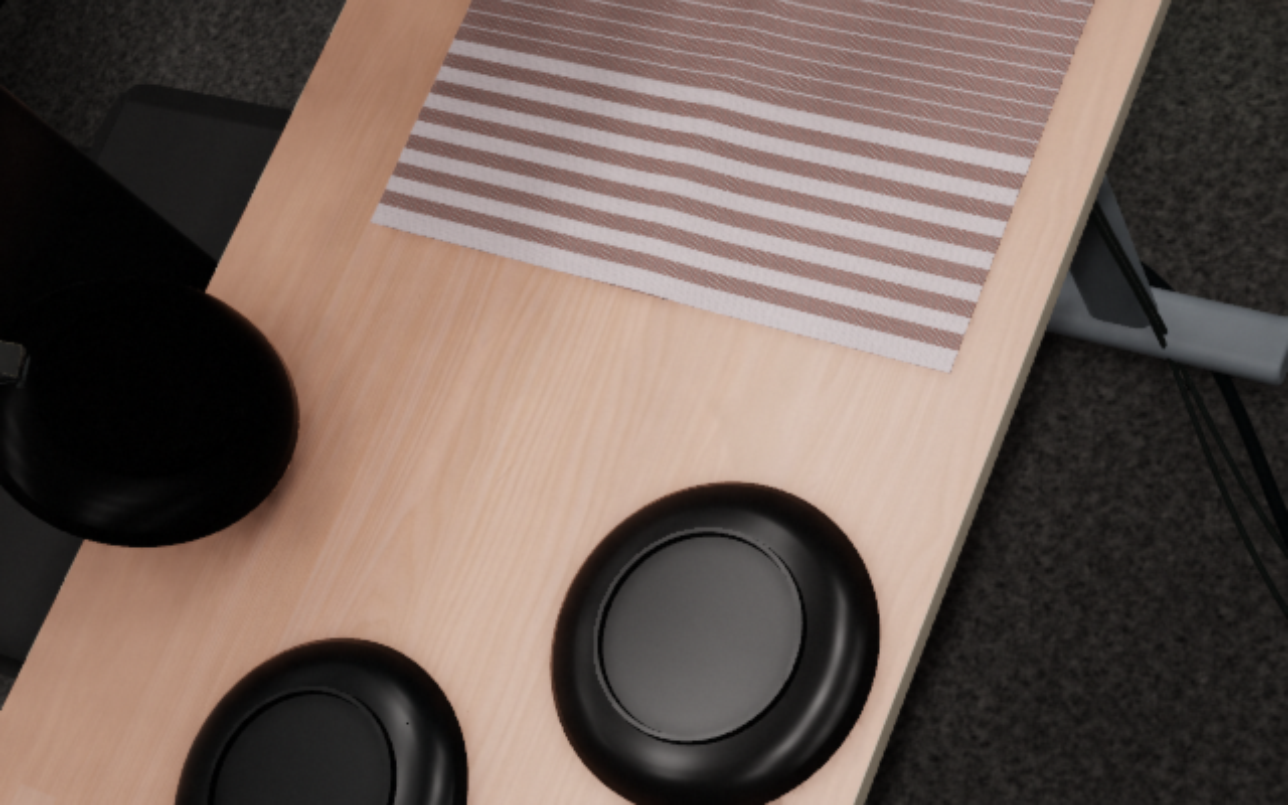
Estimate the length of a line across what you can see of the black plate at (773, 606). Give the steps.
True span ≈ 20.6 cm
Edge pixels: (551, 642), (879, 642)
Apparent span = 879 - 551 = 328 px
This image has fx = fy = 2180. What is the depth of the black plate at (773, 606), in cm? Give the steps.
Depth = focal length · true span / apparent span = 2180 · 20.6 / 328 = 136.9 cm
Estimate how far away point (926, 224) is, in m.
1.375
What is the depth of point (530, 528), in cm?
139.9
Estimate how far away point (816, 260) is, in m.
1.395
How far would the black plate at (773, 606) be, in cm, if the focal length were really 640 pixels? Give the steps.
Depth = focal length · true span / apparent span = 640 · 20.6 / 328 = 40.2 cm
